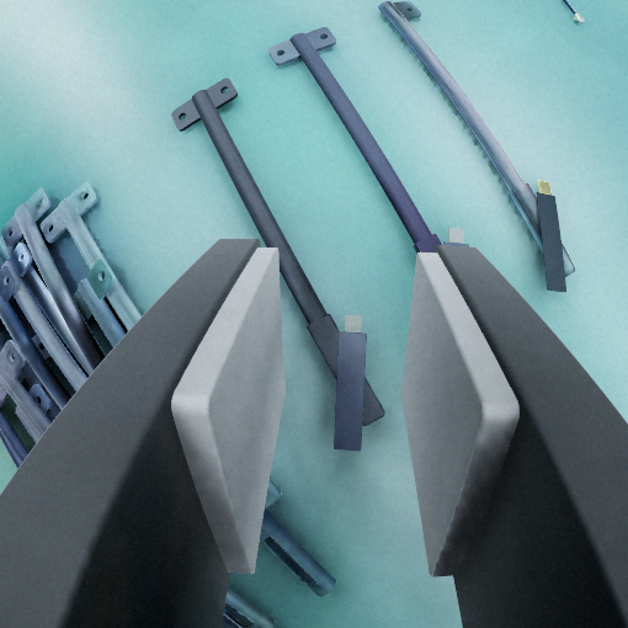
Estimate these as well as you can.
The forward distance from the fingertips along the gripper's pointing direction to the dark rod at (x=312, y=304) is 2.1 centimeters.
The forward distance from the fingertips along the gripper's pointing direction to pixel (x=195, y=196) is 3.9 centimeters.
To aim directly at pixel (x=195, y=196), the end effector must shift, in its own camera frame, up.
